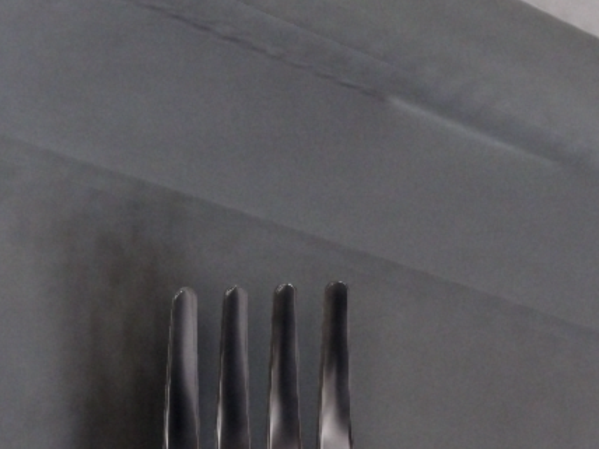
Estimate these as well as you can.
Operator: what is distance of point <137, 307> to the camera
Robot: It's roughly 166 millimeters from the lens.
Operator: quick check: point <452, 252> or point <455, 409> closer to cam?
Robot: Point <452, 252>.
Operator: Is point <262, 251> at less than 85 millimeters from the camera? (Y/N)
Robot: N
